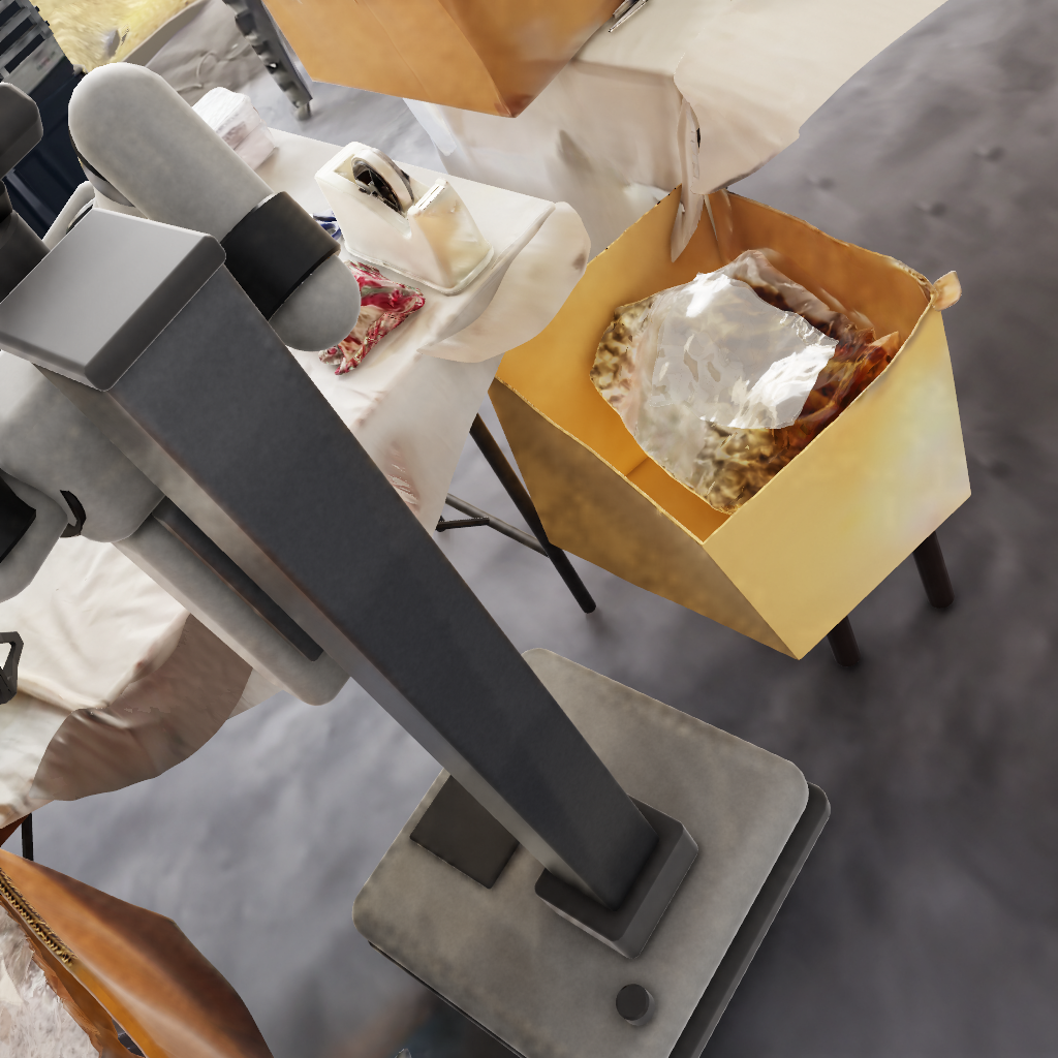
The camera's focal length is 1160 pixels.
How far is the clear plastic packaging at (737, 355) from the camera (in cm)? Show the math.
True size ≈ 15.9 cm
Opposite edges: (701, 419), (767, 303)
Size in pixels = √((767 - 701)² + (419 - 303)²) = 133 px
Distance from the camera = focal length · true size / size in pixels = 1160 · 15.9 / 133 = 138.7 cm
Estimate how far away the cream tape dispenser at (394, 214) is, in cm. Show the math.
True size ≈ 22.4 cm
Opposite edges: (316, 180), (491, 257)
Size in pixels = √((491 - 316)² + (257 - 180)²) = 191 px
Distance from the camera = focal length · true size / size in pixels = 1160 · 22.4 / 191 = 136.0 cm
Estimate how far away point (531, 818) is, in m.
1.122
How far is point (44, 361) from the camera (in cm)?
65.2
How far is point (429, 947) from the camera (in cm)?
148.2
